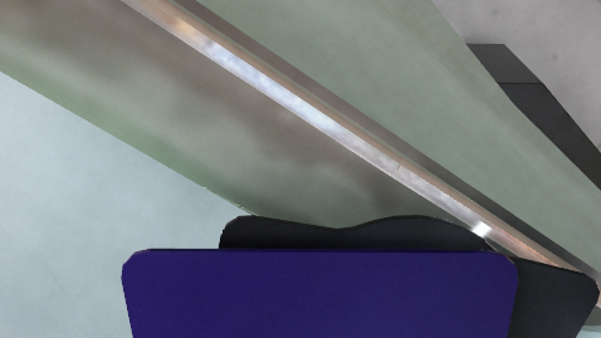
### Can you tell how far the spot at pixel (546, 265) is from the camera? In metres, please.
0.105 m

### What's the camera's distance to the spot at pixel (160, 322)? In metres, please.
0.109 m

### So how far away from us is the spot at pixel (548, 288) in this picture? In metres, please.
0.107 m

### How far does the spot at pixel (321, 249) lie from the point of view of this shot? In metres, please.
0.101 m

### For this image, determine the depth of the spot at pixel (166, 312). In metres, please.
0.108 m

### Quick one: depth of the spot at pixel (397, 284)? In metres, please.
0.104 m

